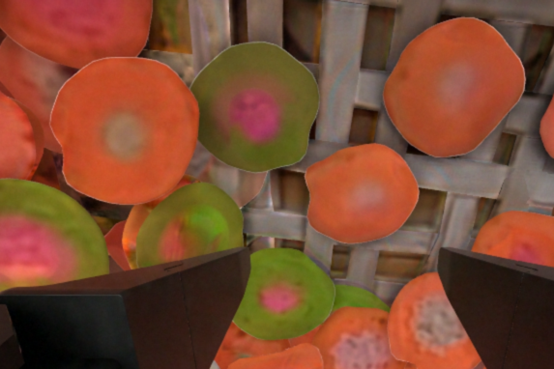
how far forward must the claw go to be level with the green cracker at (238,119)
Give it in mm.
~54 mm.
In this wrist-cam shot, is the point at (284,125) on the left or the right side of the fingers?
Left.
In this camera frame, is the orange chip at (373,175) above or below where the gripper is pointing, i.e. should it move up or down?
Up.
So is the orange chip at (373,175) left of the fingers, or right of them?
Right.
From the hand camera, give the green cracker at (238,119)'s vertical offset from the gripper centerline. Give it in mm.
Up by 46 mm.
Determine the left-right offset of the point at (274,185) from the fingertips. Give it in mm.
Left by 39 mm.
What is the lateral distance, with direction, from the gripper tips to the green cracker at (238,119)? Give it in mm.
Left by 50 mm.
